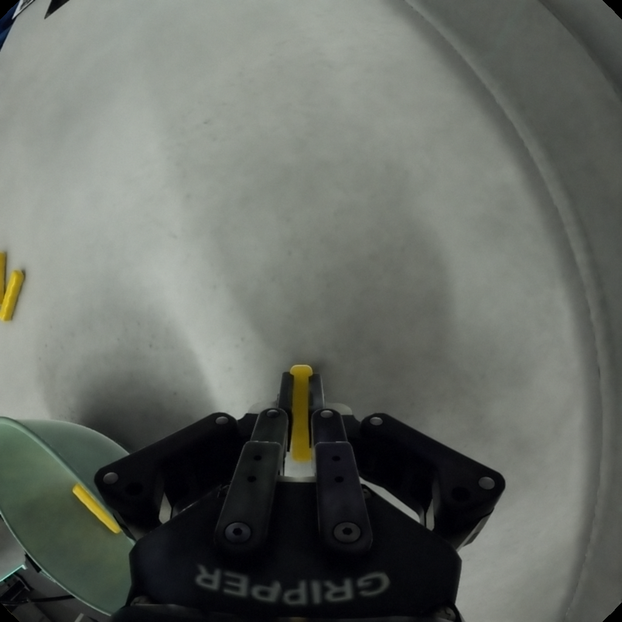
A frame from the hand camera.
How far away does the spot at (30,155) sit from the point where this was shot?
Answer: Around 6.9 in.
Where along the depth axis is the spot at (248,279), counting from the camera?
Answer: Around 6.9 in.
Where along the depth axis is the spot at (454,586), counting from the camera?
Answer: Around 1.5 in.
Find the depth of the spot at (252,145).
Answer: Around 6.8 in.
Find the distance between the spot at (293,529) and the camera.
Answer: Around 2.3 in.
